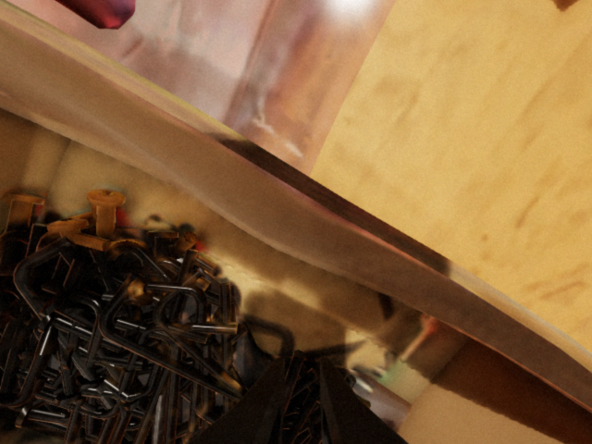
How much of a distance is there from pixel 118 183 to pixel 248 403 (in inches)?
3.74

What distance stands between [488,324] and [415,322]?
61 mm

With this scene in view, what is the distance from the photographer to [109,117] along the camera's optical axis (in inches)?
1.75

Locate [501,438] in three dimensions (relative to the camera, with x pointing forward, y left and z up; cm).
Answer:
(7.1, -6.4, -6.7)

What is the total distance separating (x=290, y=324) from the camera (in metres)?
0.106

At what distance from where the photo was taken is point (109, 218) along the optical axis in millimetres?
98

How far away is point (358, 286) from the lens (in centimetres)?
10.0

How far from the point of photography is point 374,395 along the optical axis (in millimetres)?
103

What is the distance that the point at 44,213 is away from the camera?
0.111m

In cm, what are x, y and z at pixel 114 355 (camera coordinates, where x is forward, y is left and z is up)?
(9.5, 6.7, -5.0)

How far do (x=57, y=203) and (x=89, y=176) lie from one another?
19 mm

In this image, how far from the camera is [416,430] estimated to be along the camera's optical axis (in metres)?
0.096

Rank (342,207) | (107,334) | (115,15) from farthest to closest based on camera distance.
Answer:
(107,334) > (115,15) > (342,207)

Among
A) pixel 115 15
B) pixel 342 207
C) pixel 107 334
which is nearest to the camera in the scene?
pixel 342 207

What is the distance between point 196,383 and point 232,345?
0.064 ft

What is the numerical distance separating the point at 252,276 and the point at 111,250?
2.05 inches

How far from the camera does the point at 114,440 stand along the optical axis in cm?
9.8

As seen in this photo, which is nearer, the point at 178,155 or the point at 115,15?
the point at 178,155

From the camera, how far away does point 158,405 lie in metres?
0.098

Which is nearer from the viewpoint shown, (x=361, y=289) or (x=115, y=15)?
(x=115, y=15)

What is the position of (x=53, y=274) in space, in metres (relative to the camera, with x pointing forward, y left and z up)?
(0.096, 0.088, -0.020)

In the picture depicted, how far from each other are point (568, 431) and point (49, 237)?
0.171 m

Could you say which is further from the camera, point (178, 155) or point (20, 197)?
point (20, 197)
